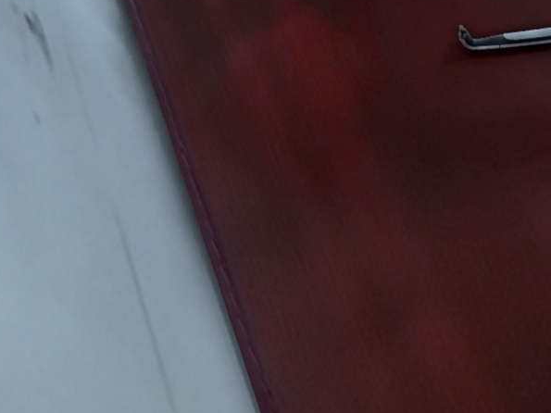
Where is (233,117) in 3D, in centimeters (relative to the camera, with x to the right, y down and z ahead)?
(-4.5, -9.7, 53.1)

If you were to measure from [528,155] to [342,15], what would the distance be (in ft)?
0.802

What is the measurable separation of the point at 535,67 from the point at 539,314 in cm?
22.4

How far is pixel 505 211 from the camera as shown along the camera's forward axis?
15.99 inches

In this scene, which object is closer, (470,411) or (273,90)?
(470,411)

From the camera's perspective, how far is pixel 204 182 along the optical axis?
0.519 m

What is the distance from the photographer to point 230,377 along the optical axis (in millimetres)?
426

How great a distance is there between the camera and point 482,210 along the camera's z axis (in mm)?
413

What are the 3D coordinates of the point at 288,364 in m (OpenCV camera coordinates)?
(0.012, 0.145, 0.433)

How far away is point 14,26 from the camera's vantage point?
1.284 ft

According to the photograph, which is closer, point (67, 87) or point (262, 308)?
point (67, 87)

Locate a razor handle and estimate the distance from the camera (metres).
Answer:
(548, 37), 0.425 metres

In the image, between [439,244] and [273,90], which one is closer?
[439,244]

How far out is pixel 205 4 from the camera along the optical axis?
1.939 feet

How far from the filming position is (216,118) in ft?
1.766

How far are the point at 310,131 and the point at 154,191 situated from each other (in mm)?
168

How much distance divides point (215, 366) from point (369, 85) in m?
0.308

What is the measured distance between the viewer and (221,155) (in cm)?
52.2
